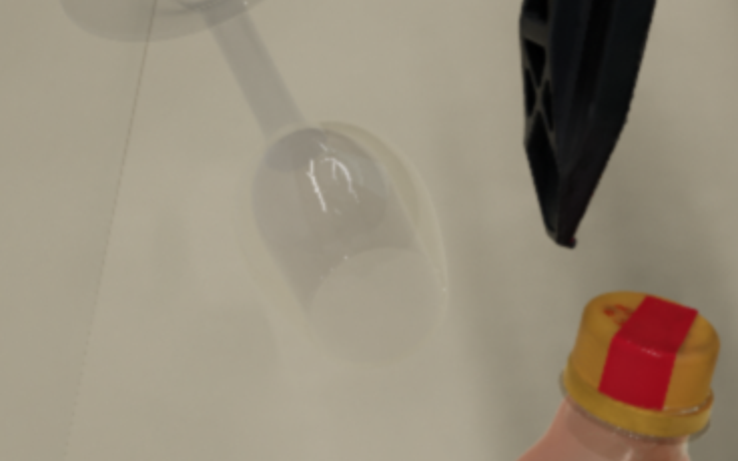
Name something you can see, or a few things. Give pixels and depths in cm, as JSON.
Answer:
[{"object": "wine glass", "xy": [343, 235], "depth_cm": 31.2}, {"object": "yellow bottle cap", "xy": [654, 355], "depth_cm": 18.3}]

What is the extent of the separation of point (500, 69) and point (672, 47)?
3.14 inches

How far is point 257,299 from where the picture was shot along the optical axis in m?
0.408

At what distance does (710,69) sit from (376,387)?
200mm

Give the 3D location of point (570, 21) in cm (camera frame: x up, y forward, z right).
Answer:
(3.6, 16.3, 3.5)

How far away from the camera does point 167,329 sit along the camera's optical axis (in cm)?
41.3

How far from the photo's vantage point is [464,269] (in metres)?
0.387

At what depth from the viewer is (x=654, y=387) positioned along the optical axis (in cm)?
18.5

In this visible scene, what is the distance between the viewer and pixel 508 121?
16.83 inches

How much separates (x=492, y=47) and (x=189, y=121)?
0.494 feet

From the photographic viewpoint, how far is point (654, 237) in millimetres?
370

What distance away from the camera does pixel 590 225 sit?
382 millimetres

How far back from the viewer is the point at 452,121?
437 millimetres

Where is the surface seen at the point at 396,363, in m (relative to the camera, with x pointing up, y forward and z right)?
(-0.050, 0.371, 0.011)
